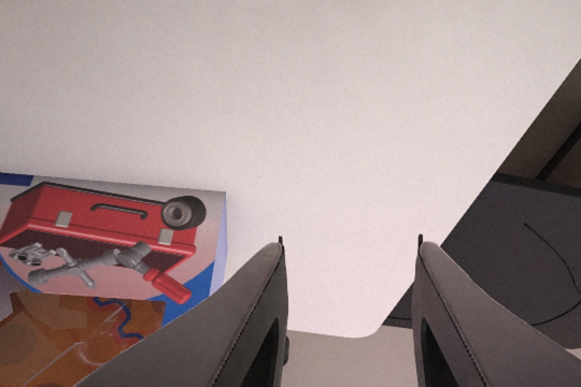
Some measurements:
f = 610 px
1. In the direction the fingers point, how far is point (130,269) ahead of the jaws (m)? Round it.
0.19 m.
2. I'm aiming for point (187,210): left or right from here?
Left.
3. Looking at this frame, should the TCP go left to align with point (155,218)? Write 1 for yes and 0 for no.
1
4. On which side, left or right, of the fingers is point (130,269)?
Left.
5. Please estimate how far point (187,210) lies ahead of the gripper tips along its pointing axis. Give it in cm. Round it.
24 cm.
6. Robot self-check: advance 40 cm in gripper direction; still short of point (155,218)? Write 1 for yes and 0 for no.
0
